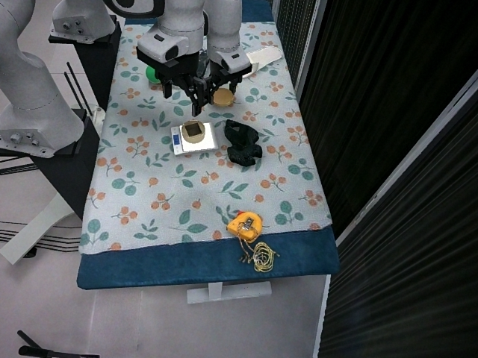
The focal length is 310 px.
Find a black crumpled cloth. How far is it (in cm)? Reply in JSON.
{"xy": [240, 151], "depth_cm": 88.9}
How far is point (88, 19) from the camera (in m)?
1.064
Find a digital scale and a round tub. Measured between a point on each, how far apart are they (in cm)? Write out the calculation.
Digital scale: pixel (208, 144), depth ≈ 89.7 cm
Round tub: pixel (194, 131), depth ≈ 91.0 cm
Gap across the image ≈ 5.7 cm
Depth gap = 91.0 − 89.7 = 1.3 cm
Total distance = √(gap across the image² + depth gap²) = √(5.7² + 1.3²) = 5.8 cm
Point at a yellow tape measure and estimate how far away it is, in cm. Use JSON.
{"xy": [250, 229], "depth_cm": 74.4}
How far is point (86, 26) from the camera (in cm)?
108.6
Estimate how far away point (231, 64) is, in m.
0.809
